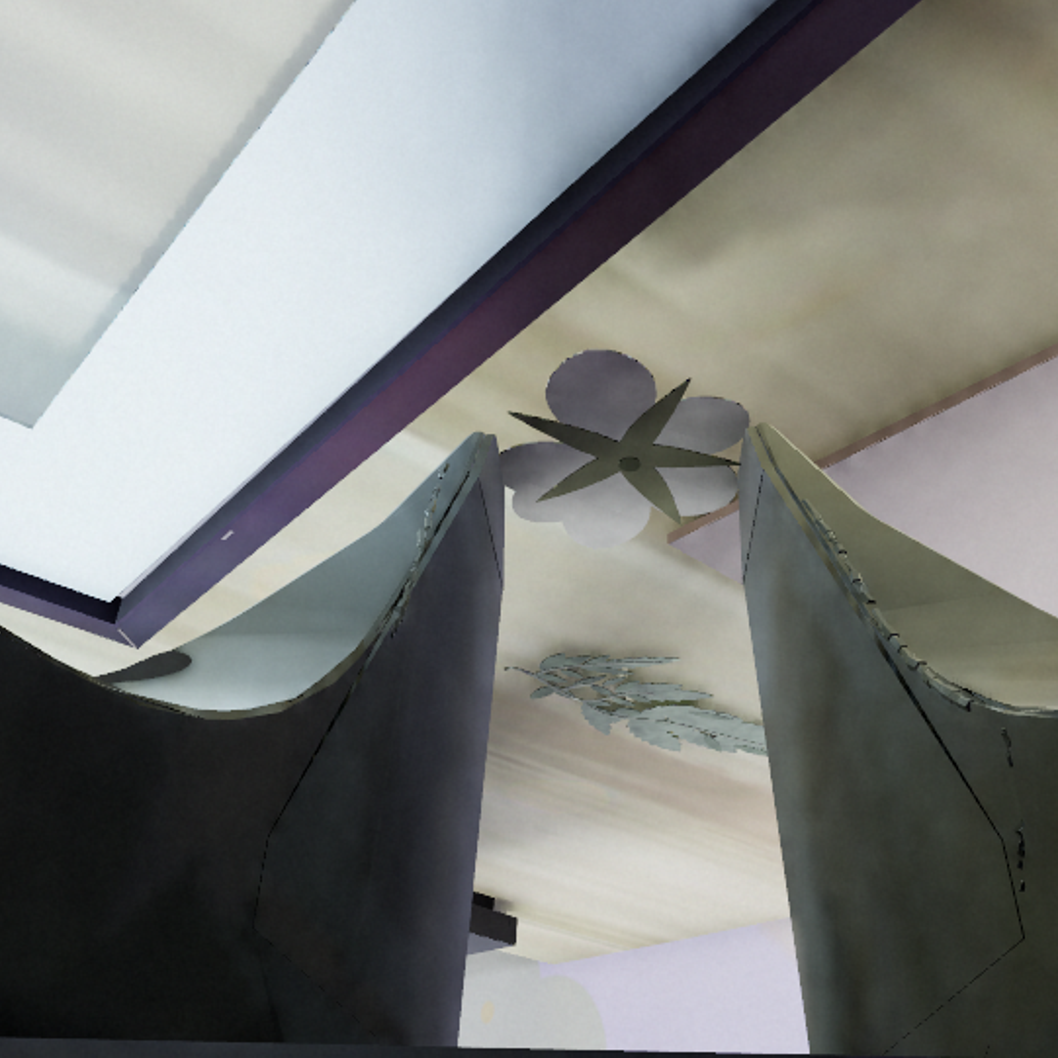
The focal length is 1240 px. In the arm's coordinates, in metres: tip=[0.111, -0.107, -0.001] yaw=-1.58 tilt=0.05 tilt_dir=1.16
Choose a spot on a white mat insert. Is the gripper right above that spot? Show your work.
White mat insert: at (390, 216)
Going straight down, the gripper lands at: (628, 138)
Error right in the image ≈ -0.029 m
Error up in the image ≈ 0.005 m, ignoring height (the point only appears below the landing spot because of the viewpoint)
Image right, in the arm's axes = (cos(yaw), sin(yaw)) = (cos(-1.58), sin(-1.58)) = (-0.009, -1.000)
Image up, in the arm's axes = (-sin(yaw), cos(yaw)) = (1.000, -0.009)
Move = error right × image right + error up × image up = -0.029 × (-0.009, -1.000) + 0.005 × (1.000, -0.009) = (0.005, 0.029) m
New position = tip + move = (0.111, -0.107) + (0.005, 0.029) = (0.116, -0.078) m
Length of the move = √(0.005² + 0.029²) = 0.029 m
Lined up (within 0.02 m)? 0.029 ≥ 0.02, so no
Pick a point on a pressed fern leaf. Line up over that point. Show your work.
Pressed fern leaf: at (726, 724)
Going straight down, the gripper lands at: (628, 138)
Error right in the image ≈ 0.025 m
Error up in the image ≈ -0.193 m
Image right, in the arm's axes = (cos(yaw), sin(yaw)) = (cos(-1.58), sin(-1.58)) = (-0.009, -1.000)
Image up, in the arm's axes = (-sin(yaw), cos(yaw)) = (1.000, -0.009)
Move = error right × image right + error up × image up = 0.025 × (-0.009, -1.000) + (-0.193) × (1.000, -0.009) = (-0.193, -0.023) m
New position = tip + move = (0.111, -0.107) + (-0.193, -0.023) = (-0.082, -0.130) m
Length of the move = √((-0.193)² + (-0.023)²) = 0.194 m
Lined up already (within 0.02 m)? 0.194 ≥ 0.02, so no
